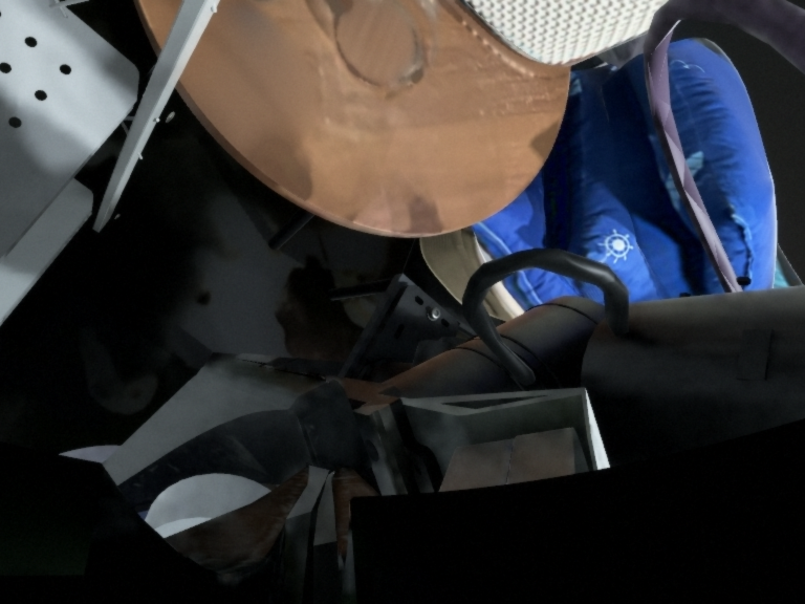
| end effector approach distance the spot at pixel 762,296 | 3.9 cm. |
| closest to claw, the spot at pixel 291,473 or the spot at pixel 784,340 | The spot at pixel 291,473. |
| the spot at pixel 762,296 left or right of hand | Right. |
